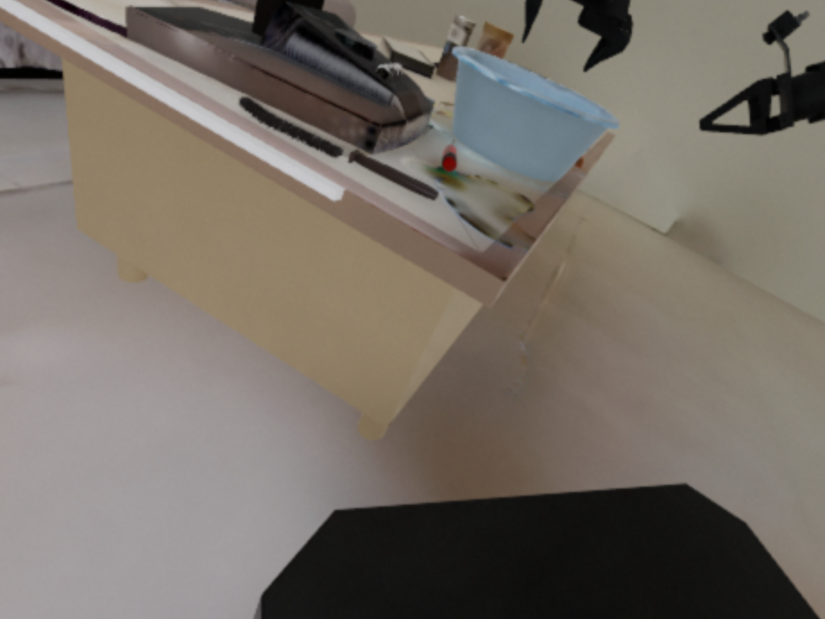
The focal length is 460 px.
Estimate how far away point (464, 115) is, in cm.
67.9
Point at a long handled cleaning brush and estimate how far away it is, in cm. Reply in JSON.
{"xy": [355, 156], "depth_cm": 46.4}
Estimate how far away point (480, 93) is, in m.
0.636
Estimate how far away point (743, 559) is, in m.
0.551
